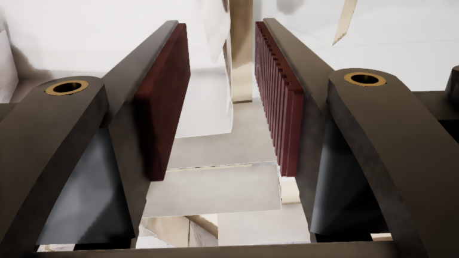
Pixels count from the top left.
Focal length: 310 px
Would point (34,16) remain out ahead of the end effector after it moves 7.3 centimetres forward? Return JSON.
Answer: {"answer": false}
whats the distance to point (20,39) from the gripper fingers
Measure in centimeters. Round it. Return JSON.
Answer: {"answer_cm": 11}
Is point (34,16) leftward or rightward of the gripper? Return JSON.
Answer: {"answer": "left"}
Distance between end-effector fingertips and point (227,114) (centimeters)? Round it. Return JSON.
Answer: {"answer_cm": 3}
